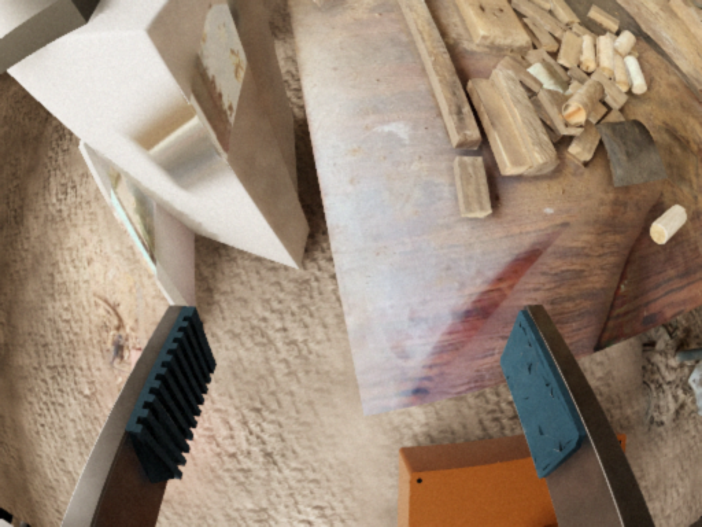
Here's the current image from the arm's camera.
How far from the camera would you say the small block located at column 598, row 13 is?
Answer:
Maybe 12.0 inches.
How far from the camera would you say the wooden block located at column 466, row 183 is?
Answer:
Maybe 9.7 inches.
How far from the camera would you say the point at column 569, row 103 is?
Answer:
Maybe 9.2 inches.
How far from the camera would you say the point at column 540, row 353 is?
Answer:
Maybe 3.0 inches.
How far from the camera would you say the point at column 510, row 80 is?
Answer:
Maybe 10.2 inches.
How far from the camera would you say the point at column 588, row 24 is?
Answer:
Maybe 12.5 inches.
